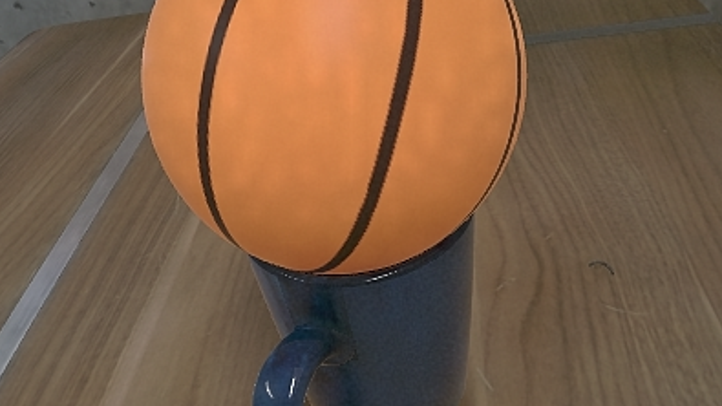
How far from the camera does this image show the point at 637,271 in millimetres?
330

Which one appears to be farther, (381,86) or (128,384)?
(128,384)

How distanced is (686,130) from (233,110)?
1.191ft

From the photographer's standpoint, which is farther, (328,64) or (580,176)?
(580,176)

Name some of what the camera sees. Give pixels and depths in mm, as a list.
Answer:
- orange ball (289, 28): 147 mm

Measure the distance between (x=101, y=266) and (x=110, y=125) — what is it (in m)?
0.203

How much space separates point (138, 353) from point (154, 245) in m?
0.093

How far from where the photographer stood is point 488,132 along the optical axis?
0.168 meters

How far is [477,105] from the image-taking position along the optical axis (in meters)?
0.162

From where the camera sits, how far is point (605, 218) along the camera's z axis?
366 mm

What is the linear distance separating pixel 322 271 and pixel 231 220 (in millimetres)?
33

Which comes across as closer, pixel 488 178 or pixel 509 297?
pixel 488 178

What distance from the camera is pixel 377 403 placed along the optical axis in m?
0.237

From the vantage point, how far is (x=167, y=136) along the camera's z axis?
170mm

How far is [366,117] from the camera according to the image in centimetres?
14.9

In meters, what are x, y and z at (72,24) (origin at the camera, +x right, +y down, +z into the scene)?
(-0.367, -0.225, 0.812)

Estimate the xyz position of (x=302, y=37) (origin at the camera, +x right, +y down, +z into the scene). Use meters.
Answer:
(-0.013, -0.037, 0.147)

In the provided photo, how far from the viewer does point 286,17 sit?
0.483ft
